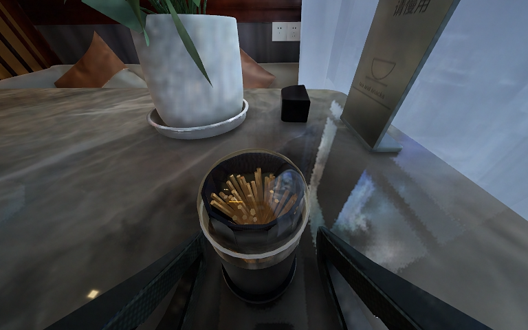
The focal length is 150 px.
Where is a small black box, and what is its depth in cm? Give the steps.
Location: (291, 99)
Endpoints: (280, 102), (310, 104)
Span in pixels = √((310 − 280)² + (104 − 102)²) = 30 px
Physical span ≈ 4.7 cm
Distance from the camera = focal length × physical span ÷ span in pixels = 150 × 4.7 ÷ 30 = 23.5 cm
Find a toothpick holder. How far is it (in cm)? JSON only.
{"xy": [259, 291], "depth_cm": 7.8}
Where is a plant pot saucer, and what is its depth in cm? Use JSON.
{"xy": [159, 123], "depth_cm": 24.8}
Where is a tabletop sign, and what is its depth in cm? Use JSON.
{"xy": [388, 38], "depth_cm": 15.9}
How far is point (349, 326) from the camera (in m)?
0.064
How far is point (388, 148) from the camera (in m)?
0.186
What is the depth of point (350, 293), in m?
0.072
